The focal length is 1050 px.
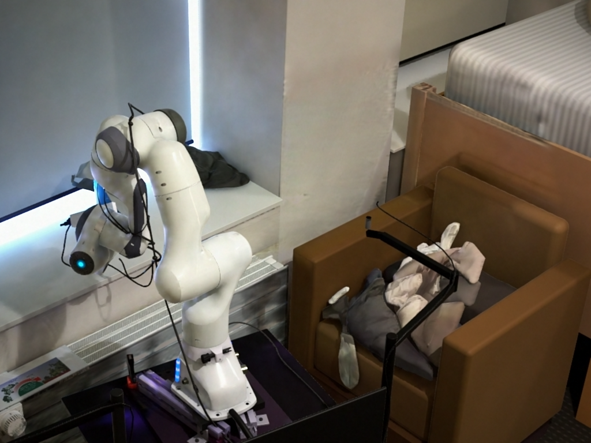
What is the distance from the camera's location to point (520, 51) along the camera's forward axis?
359.0 cm

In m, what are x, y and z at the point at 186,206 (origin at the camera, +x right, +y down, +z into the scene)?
(-0.242, -0.033, 2.341)

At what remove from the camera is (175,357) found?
3.191 meters

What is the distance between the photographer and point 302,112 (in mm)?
3346

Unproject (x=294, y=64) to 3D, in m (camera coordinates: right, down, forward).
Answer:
(-0.003, -0.480, 3.225)

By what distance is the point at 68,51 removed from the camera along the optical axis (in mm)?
3124

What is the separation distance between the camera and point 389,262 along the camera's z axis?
141.32 inches

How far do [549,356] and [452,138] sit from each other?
32.11 inches

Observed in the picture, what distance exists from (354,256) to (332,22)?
75.0 cm

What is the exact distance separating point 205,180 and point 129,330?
2.056 ft

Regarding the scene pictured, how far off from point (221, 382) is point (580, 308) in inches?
55.32

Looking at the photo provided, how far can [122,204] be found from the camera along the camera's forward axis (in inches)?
123.56

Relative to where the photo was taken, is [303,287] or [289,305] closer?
[303,287]

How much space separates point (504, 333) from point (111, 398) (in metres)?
1.337

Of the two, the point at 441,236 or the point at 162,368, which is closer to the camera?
the point at 162,368

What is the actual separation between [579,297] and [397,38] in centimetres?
104.2

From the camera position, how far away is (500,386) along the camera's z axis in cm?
315.8

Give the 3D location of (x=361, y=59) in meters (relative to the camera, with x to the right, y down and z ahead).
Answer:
(0.216, -0.530, 3.446)

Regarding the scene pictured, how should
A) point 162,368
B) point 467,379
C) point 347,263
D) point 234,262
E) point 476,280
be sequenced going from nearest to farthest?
point 234,262 < point 162,368 < point 467,379 < point 476,280 < point 347,263

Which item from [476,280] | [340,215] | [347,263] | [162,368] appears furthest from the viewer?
[340,215]

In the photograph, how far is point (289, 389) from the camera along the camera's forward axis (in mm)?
2680

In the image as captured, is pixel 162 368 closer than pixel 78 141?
Yes

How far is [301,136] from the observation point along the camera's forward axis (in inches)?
133.51
